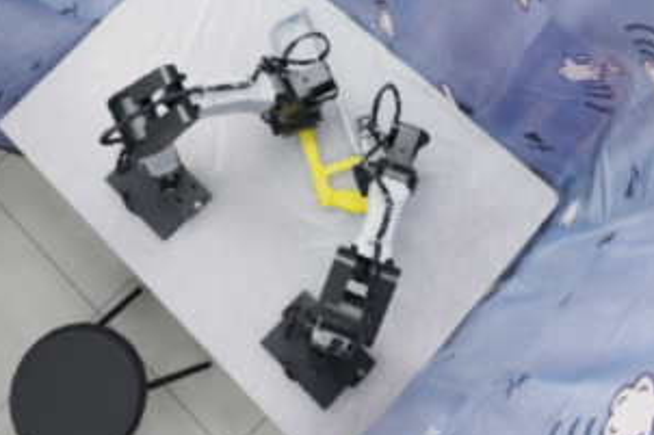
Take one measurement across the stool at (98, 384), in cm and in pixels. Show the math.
Real size ≈ 31.6 cm
Edge pixels: (49, 331), (138, 427)
Size in the image = √((138 - 49)² + (427 - 331)²) = 131 px
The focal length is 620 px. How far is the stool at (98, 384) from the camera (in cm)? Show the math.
Depth = focal length · real size / size in the image = 620 · 31.6 / 131 = 149.6 cm
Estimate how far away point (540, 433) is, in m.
0.613
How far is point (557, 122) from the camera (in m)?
1.149
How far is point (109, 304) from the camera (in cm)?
195.1
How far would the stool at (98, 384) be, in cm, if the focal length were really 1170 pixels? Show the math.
Depth = focal length · real size / size in the image = 1170 · 31.6 / 131 = 282.2 cm
